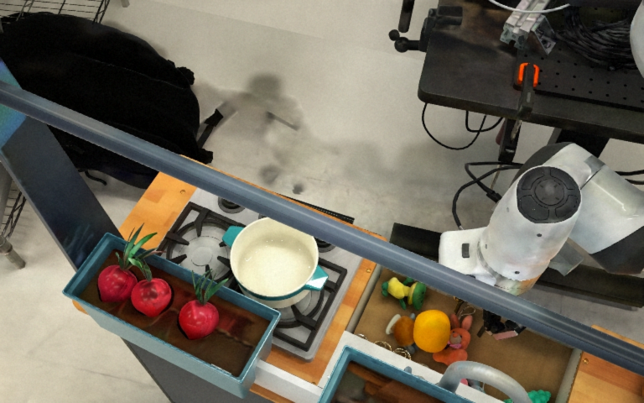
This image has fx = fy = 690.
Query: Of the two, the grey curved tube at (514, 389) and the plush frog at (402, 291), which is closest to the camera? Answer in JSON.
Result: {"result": "grey curved tube"}
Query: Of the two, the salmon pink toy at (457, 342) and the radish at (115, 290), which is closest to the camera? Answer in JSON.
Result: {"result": "radish"}
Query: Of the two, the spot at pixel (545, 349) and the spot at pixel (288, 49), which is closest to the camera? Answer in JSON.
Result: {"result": "spot at pixel (545, 349)"}
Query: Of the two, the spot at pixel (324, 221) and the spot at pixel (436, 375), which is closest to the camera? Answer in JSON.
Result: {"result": "spot at pixel (324, 221)"}
